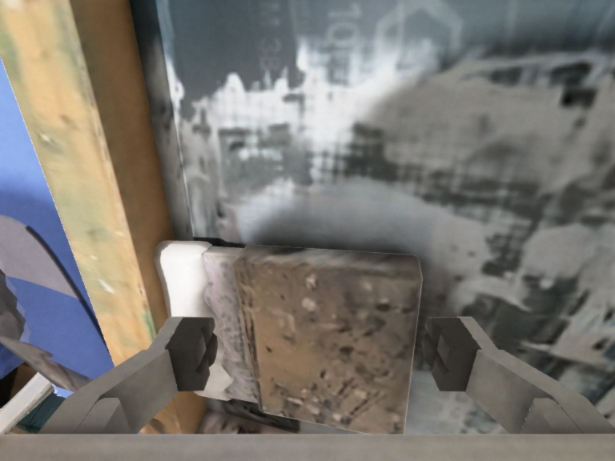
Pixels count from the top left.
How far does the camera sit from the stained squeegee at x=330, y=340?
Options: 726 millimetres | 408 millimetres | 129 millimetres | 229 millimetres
129 millimetres
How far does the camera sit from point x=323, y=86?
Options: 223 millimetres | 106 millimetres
106 millimetres
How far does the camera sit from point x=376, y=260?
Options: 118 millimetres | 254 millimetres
118 millimetres
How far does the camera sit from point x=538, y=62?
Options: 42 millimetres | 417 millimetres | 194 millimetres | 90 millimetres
90 millimetres
